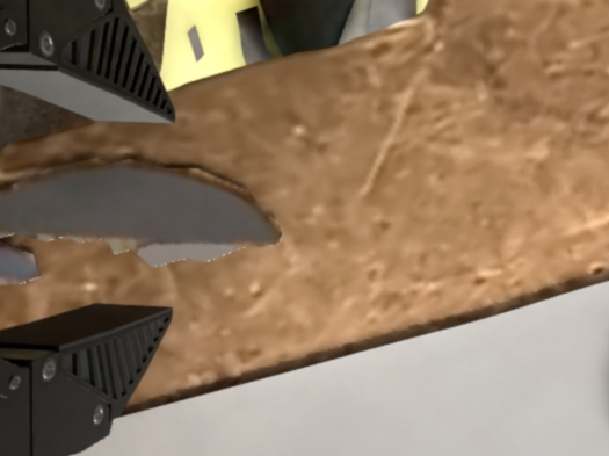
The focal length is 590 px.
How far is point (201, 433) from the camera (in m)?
0.232
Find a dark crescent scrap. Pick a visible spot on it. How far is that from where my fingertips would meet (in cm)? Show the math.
Where the fingertips would meet: pixel (141, 215), depth ≈ 20.2 cm
Dark crescent scrap: pixel (204, 225), depth ≈ 22.6 cm
Forward = object depth - fingertip depth = 22.6 - 20.2 = 2.4 cm
Right of the fingertips ≈ 1.6 cm
Down from the fingertips ≈ 0.2 cm
Total distance = √(forward² + right² + down²) = √(2.4² + 1.6² + 0.2²) = 2.9 cm
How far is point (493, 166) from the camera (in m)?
0.229
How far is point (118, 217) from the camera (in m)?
0.224
